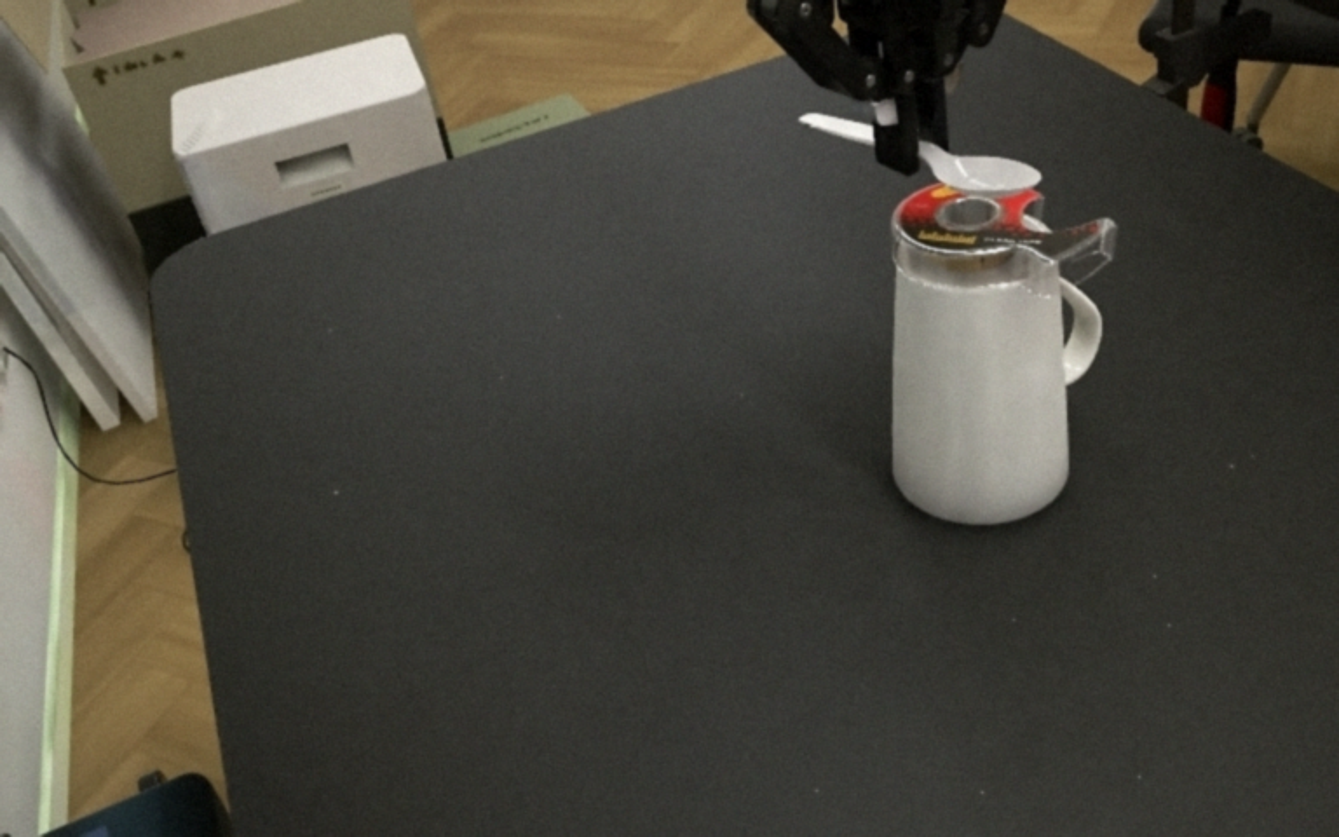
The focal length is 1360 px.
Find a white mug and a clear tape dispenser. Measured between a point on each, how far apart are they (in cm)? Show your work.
White mug: pixel (975, 415), depth ≈ 60.4 cm
Clear tape dispenser: pixel (970, 250), depth ≈ 56.3 cm
Gap in the image plane ≈ 7.0 cm
Depth gap = 60.4 - 56.3 = 4.1 cm
Distance = sqrt(gap in the image plane^2 + depth gap^2) = sqrt(7.0^2 + 4.1^2) = 8.1 cm
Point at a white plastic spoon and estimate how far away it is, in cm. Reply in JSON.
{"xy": [1019, 180], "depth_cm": 54.5}
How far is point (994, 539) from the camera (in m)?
0.633
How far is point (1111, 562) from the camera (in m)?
0.611
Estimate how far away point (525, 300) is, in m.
0.862
